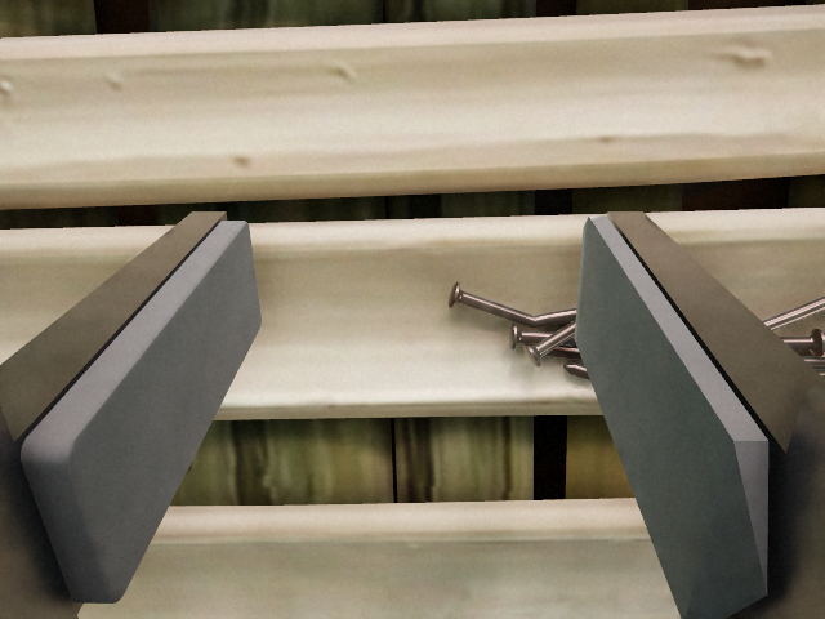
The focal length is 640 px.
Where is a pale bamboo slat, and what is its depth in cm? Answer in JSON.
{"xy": [208, 115], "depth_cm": 9.8}
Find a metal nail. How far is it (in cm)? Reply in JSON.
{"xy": [543, 350], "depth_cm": 9.7}
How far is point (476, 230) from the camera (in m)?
0.098
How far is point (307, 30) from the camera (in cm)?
9.6
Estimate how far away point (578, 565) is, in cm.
10.5
